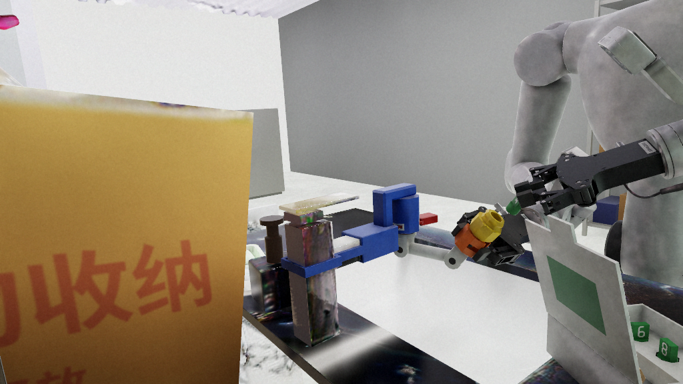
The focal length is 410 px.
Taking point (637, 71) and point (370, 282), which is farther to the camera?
point (370, 282)

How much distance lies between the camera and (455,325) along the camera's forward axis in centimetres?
78.6

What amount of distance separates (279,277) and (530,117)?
672 millimetres

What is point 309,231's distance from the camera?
47.6 cm

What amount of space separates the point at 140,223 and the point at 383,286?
21.02 inches

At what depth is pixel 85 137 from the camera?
0.409m

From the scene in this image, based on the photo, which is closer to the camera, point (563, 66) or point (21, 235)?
point (21, 235)

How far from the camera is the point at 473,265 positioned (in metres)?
0.771

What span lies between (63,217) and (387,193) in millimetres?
374

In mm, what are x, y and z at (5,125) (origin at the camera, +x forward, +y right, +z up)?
(369, -299, 60)

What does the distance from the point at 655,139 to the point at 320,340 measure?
1.426 ft

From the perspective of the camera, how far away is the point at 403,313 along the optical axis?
2.714ft

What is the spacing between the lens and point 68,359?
422 mm

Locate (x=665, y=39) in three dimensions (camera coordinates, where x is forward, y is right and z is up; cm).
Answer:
(62.8, 49.0, 23.1)

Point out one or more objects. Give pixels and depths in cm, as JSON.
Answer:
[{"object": "blue attachment", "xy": [385, 211], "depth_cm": 57.3}, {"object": "tap", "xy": [311, 224], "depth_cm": 48.7}, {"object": "grey pipe link", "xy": [462, 252], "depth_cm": 55.8}, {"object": "green peg", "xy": [671, 352], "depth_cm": 39.0}]

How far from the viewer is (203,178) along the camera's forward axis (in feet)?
1.606

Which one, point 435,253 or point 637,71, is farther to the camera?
point 435,253

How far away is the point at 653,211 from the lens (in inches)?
28.23
